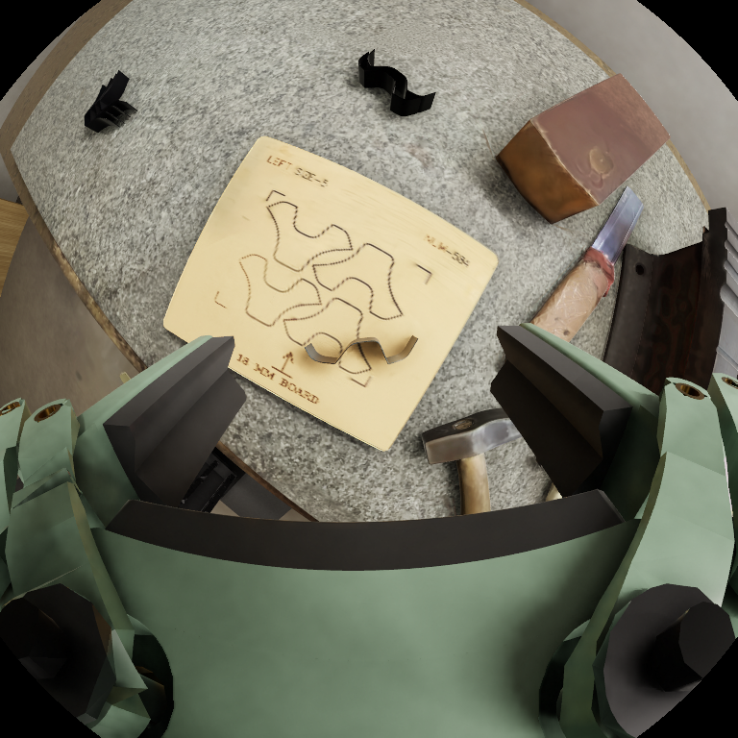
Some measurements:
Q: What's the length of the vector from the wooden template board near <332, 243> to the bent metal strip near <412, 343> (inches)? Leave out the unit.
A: 3.4
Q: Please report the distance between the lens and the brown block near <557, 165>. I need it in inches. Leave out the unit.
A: 5.8
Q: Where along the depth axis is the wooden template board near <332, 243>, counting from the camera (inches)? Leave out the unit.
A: 7.8
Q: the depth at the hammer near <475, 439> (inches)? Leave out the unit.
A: 8.6
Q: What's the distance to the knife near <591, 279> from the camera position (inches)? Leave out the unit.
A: 8.0
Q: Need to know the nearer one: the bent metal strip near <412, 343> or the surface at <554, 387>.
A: surface at <554, 387>
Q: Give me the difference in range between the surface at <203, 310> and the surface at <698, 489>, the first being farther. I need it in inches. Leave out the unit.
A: 7.5
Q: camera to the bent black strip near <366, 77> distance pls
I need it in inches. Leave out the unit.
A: 6.8
